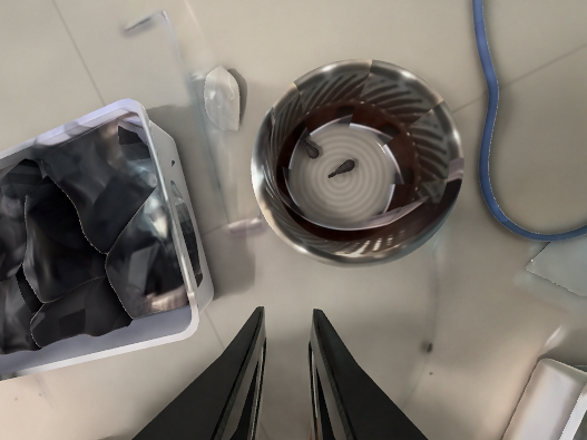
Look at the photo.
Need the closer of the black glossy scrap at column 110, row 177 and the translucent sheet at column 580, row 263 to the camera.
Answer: black glossy scrap
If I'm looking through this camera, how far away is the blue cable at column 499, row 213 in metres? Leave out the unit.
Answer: 0.234
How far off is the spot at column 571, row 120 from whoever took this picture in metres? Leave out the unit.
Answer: 0.239
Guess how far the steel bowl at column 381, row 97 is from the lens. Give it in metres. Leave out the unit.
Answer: 0.201
